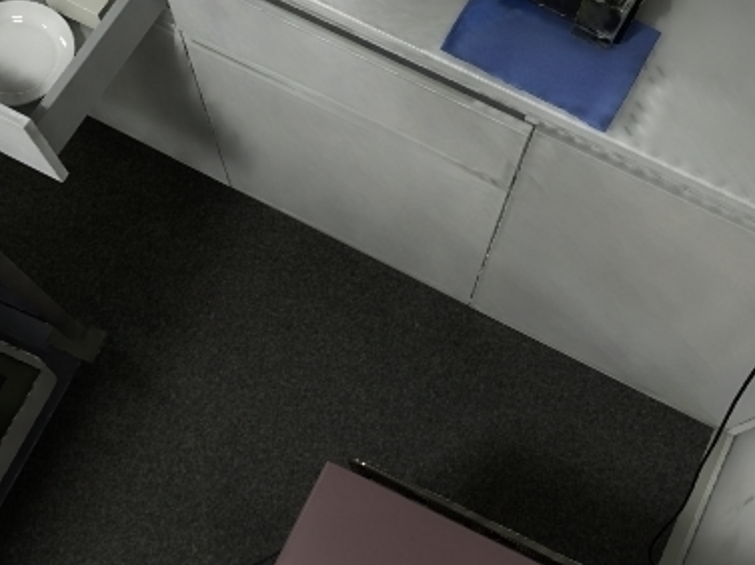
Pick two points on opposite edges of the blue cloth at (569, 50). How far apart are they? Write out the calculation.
Physical size ≈ 24.1 cm
Opposite edges: (469, 0), (632, 82)
Apparent size = √((632 − 469)² + (82 − 0)²) = 182 px
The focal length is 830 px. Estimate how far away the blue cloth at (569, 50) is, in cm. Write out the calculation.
Distance from the camera = focal length × physical size ÷ apparent size = 830 × 24.1 ÷ 182 = 109.9 cm
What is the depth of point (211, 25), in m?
1.276
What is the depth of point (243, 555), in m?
1.769
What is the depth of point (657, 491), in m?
1.835
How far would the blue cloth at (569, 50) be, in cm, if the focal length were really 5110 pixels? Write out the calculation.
Distance from the camera = focal length × physical size ÷ apparent size = 5110 × 24.1 ÷ 182 = 676.7 cm
